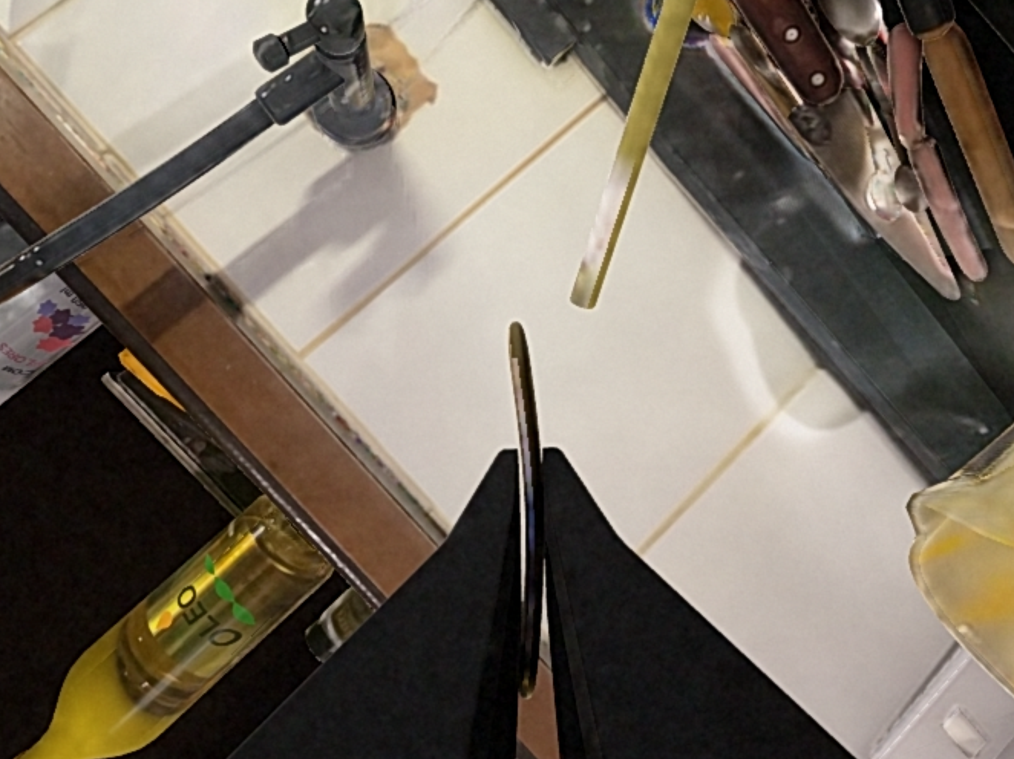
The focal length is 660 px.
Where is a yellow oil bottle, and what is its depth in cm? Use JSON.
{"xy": [111, 678], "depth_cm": 40.0}
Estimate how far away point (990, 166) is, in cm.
33.2
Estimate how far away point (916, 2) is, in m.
0.299
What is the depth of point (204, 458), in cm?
49.7
